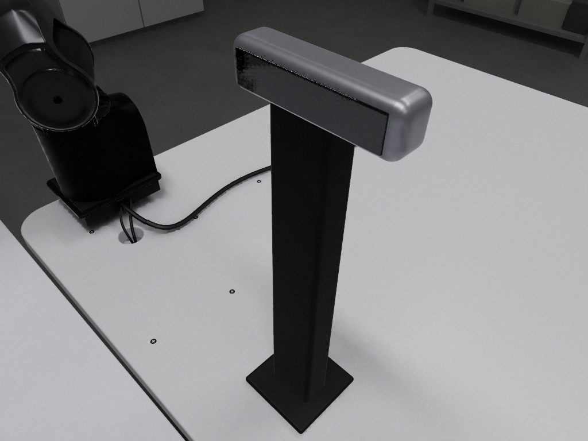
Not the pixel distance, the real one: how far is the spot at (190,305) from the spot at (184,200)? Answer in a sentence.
Taking depth into account, the spot at (190,305) and the spot at (184,200) are 0.149 m apart.
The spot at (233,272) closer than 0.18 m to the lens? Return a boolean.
False
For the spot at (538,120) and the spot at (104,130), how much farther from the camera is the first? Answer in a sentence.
Depth-wise, the spot at (538,120) exceeds the spot at (104,130) by 0.239 m.
